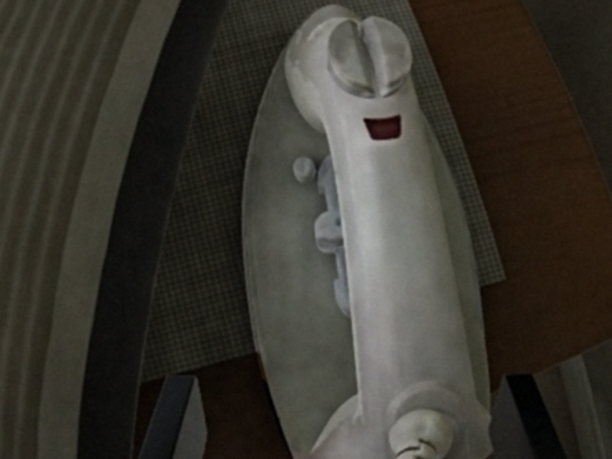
Q1. Horizontal and vertical move so the jaws point at the nightstand at (486, 91) in centimetres? Round it. Spell it out.
A1. Nine centimetres right and four centimetres up.

Q2. Horizontal and vertical move so the jaws point at the spot at (32, 158) in centimetres? Round it. Spell it out.
A2. Nine centimetres left and five centimetres up.

Q3. Is the separation between the white iron at (365, 316) and the tool tip below 5 centimetres?
A3. Yes.

Q4. How far back from the lens is the nightstand at (486, 91) in centimetres? Round it. Spell it out.
A4. Thirty centimetres.

